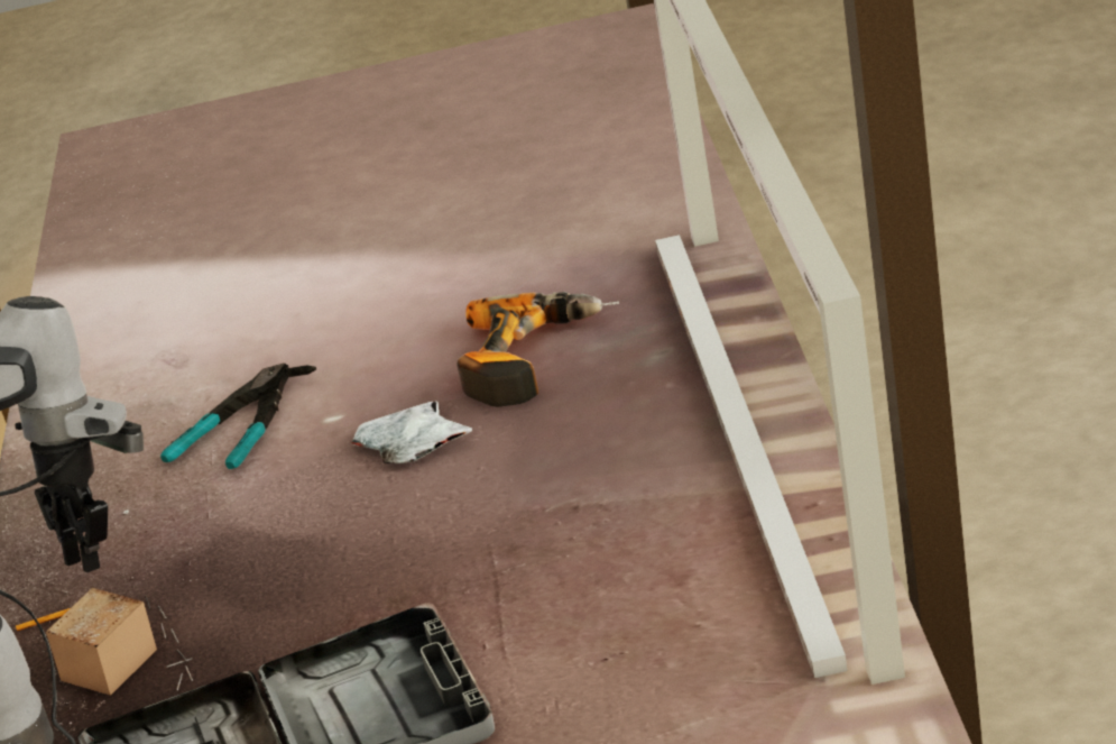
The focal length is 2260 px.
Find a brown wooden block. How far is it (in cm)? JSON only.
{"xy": [110, 645], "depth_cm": 290.5}
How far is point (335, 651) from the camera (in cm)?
287.2
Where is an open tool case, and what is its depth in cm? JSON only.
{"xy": [322, 694], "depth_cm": 281.7}
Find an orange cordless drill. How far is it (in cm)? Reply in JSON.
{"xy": [514, 314], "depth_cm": 346.2}
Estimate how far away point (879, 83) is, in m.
2.768
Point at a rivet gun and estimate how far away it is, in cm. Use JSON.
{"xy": [269, 388], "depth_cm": 347.0}
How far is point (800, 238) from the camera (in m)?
2.495
